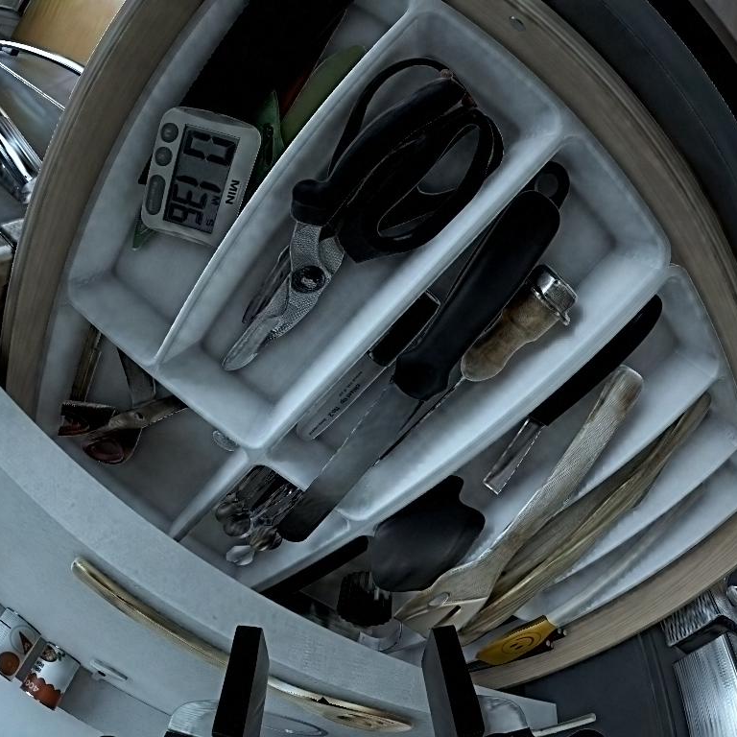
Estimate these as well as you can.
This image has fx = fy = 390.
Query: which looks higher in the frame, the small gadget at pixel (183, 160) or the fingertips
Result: The small gadget at pixel (183, 160) is higher in the frame.
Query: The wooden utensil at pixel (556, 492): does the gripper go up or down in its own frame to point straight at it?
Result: For pointing at the wooden utensil at pixel (556, 492), the required vertical shift in the gripper's own frame is down.
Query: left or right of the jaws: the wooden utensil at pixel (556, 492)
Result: Pretty sure it's right.
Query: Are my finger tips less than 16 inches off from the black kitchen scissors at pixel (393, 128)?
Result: Yes
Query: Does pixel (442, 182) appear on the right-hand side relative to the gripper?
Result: Yes
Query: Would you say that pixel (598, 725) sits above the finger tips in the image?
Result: No.
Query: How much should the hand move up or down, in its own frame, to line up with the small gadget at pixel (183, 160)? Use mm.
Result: The gripper's vertical error to the small gadget at pixel (183, 160), expressed in its own frame, is 167 millimeters up.
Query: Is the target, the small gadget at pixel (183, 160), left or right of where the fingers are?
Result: The small gadget at pixel (183, 160)? left.
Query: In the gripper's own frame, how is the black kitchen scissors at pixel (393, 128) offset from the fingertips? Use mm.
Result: Move the gripper 24 millimeters to the right, 169 millimeters up and 113 millimeters forward.
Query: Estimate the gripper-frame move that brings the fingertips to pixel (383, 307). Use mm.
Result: The fingertips will meet pixel (383, 307) after a gripper-frame move of 23 millimeters to the right, 79 millimeters up and 137 millimeters forward.
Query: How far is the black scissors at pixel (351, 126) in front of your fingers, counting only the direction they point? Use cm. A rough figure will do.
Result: Roughly 13 centimeters.
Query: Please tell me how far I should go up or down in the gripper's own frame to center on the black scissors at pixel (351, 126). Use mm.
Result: The up/down move of the end effector in its own frame that lines it up with the black scissors at pixel (351, 126) is 174 millimeters up.
